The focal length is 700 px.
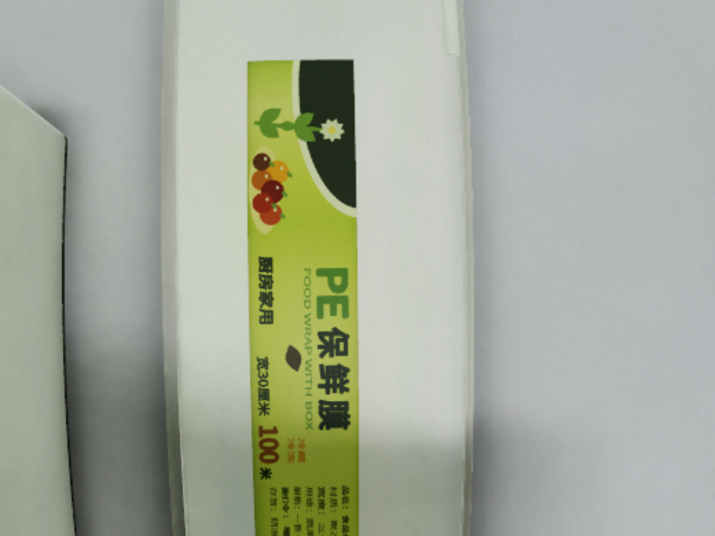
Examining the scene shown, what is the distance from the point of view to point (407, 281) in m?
0.183

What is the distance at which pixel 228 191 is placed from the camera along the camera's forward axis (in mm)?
182

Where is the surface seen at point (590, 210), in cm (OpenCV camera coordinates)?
(7.4, -2.0, 21.7)

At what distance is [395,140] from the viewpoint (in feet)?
0.608

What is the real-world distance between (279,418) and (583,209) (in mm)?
115

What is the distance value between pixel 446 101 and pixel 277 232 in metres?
0.058

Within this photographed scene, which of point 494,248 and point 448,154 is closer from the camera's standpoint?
point 448,154

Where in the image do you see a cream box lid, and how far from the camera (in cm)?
(270, 535), 17.7 cm

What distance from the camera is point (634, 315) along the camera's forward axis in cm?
21.6

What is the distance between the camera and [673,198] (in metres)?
0.219

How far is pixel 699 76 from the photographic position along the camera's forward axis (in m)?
0.223

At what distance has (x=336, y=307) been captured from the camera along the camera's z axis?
0.595 ft

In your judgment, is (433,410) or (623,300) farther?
(623,300)

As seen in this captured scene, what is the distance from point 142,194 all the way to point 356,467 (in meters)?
0.104

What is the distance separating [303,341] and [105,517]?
0.089 meters

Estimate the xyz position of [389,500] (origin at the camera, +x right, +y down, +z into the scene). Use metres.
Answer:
(0.009, 0.062, 0.180)

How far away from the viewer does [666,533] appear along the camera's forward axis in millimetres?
212
